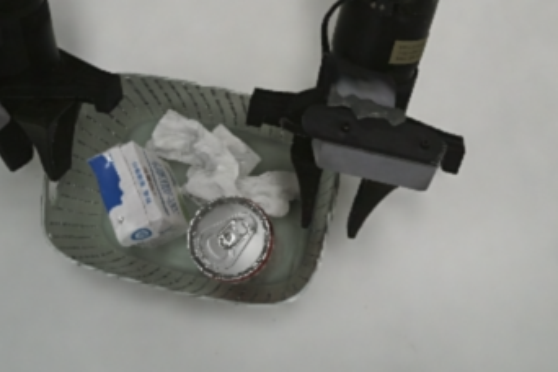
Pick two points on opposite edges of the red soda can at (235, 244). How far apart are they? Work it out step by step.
Real size ≈ 5.7 cm
Edges: (235, 196), (235, 283)
Apparent size = 283 - 196 = 87 px
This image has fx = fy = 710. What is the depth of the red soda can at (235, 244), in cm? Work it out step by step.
Depth = focal length × real size / apparent size = 710 × 5.7 / 87 = 46.5 cm
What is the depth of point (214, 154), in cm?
59.1
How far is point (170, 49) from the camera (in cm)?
65.0
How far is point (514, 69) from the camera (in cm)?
64.0
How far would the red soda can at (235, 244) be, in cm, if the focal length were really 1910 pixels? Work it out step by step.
Depth = focal length × real size / apparent size = 1910 × 5.7 / 87 = 125.1 cm
